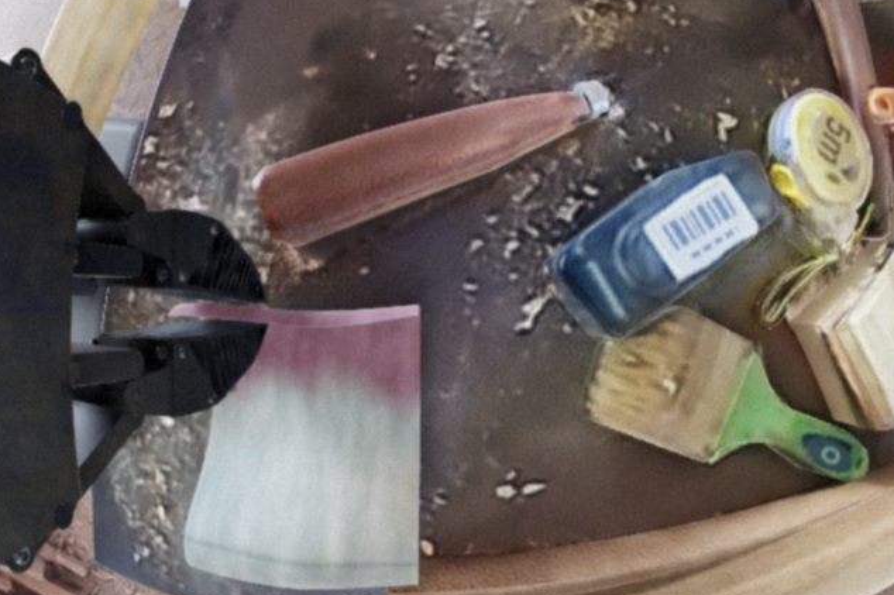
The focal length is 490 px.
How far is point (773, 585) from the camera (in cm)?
14.2
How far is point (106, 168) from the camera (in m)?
0.094
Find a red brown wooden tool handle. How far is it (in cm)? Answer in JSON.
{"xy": [309, 203], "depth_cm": 17.3}
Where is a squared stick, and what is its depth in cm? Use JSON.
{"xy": [561, 580], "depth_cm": 17.5}
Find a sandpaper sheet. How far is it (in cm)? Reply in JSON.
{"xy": [310, 480], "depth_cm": 18.4}
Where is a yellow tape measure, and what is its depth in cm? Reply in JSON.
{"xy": [812, 133], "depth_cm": 16.9}
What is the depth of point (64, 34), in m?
0.113
